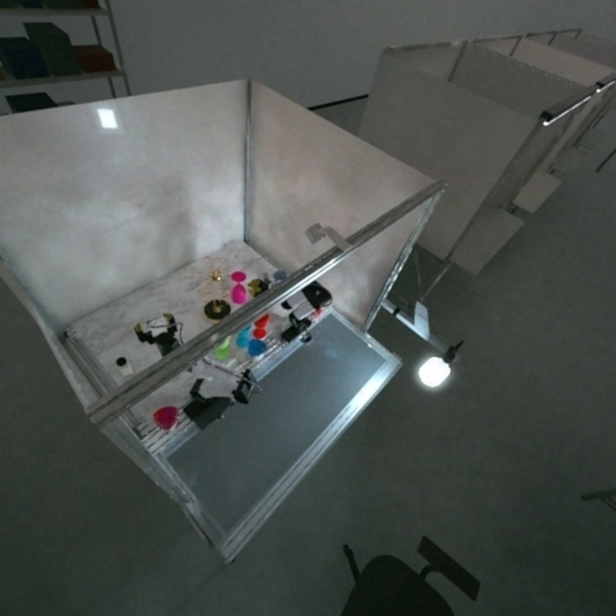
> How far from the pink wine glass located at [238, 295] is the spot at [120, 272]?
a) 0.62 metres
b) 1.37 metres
a) 0.62 metres
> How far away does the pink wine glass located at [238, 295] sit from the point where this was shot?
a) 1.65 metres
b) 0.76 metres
a) 1.65 metres
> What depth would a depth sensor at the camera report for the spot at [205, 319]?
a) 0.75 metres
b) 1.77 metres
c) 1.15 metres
b) 1.77 metres
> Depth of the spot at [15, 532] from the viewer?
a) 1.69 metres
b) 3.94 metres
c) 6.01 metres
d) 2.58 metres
a) 1.69 metres
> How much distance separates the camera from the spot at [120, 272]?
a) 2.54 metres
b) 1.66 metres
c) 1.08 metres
b) 1.66 metres
